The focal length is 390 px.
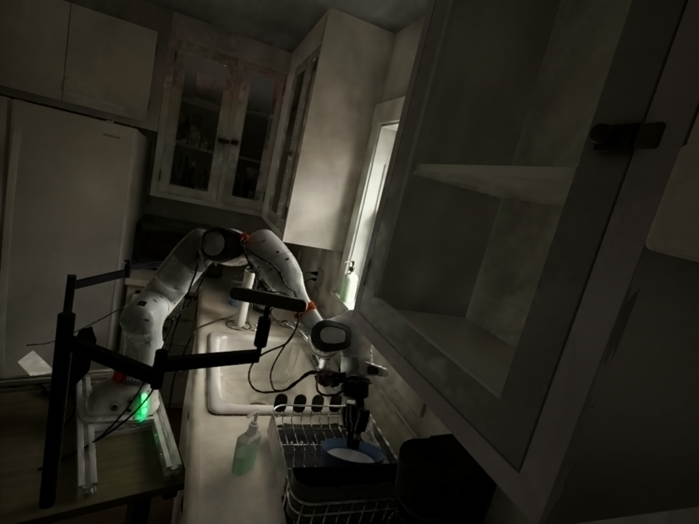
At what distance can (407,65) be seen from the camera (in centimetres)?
168.5

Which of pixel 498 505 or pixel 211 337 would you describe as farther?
pixel 211 337

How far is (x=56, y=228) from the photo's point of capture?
196.0cm

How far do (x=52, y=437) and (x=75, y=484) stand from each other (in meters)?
0.21

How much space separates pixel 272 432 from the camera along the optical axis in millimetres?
1084

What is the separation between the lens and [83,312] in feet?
6.88

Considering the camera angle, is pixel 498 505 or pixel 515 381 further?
pixel 498 505

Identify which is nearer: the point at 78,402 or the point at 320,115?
the point at 78,402

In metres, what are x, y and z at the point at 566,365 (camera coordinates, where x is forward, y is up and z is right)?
(0.432, -0.114, 0.239)

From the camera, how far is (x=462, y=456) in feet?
2.75

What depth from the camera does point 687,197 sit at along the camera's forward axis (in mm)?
343

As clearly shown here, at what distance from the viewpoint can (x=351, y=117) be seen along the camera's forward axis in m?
1.88

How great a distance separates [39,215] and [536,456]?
231.8 centimetres

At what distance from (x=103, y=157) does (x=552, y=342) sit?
85.64 inches

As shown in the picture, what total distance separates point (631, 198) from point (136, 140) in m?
2.20

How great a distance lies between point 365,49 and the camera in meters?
1.82

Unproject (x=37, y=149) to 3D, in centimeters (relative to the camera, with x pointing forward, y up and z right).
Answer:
(185.5, 53.3, -147.4)

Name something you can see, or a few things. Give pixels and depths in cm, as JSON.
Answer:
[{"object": "pale green soap dispenser", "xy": [348, 286], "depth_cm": 184.7}, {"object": "pump bottle", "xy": [243, 465], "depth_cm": 102.8}, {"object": "blue bowl", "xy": [330, 462], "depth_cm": 97.6}]
